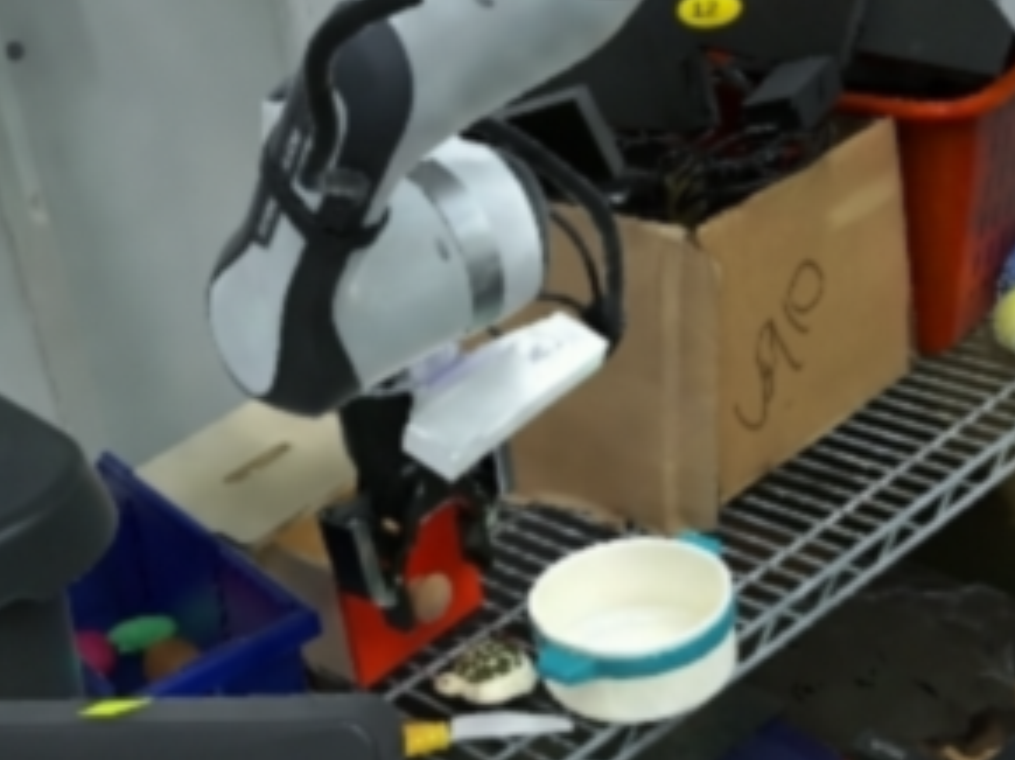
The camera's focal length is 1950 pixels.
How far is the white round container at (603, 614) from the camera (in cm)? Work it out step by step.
Actual size: about 12.2 cm
Opposite edges: (532, 640), (734, 620)
Size in pixels = sqrt((734 - 532)^2 + (640 - 620)^2) = 203 px
Depth = focal length * actual size / size in pixels = 1950 * 12.2 / 203 = 117.2 cm
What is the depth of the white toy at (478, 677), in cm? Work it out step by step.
Actual size: about 6.0 cm
Opposite edges: (440, 693), (528, 658)
Size in pixels = sqrt((528 - 440)^2 + (693 - 658)^2) = 95 px
Depth = focal length * actual size / size in pixels = 1950 * 6.0 / 95 = 123.2 cm
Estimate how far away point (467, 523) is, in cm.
123.2
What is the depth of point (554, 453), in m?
1.406
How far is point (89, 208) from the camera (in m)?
2.130
